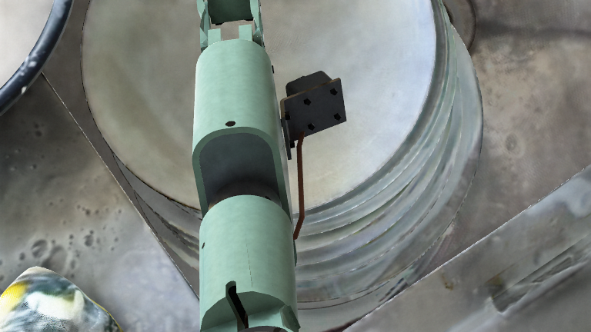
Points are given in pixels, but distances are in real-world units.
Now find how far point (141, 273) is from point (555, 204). 0.29 m
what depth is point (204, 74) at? 1.19 m
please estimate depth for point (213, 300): 1.07 m
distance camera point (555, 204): 1.59 m
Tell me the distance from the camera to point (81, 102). 1.96 m
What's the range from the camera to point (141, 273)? 1.60 m
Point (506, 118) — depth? 1.94 m
